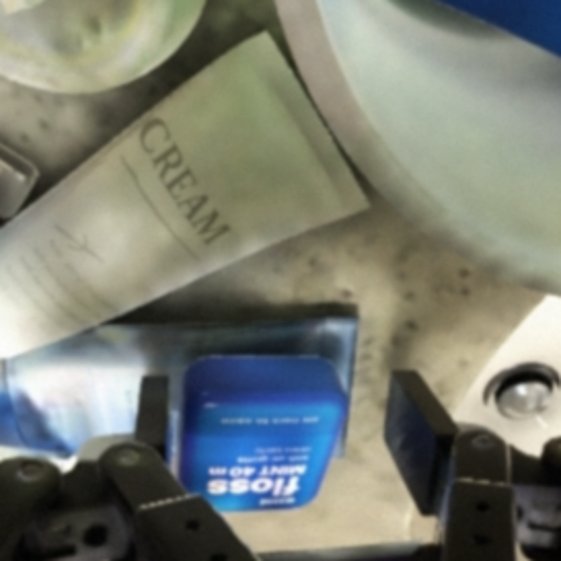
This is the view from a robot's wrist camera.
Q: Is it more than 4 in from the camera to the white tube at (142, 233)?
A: Yes
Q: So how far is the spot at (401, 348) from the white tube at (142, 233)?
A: 3 in
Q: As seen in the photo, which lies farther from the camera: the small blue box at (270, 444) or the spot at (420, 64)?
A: The small blue box at (270, 444)
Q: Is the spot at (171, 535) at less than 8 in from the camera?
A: Yes
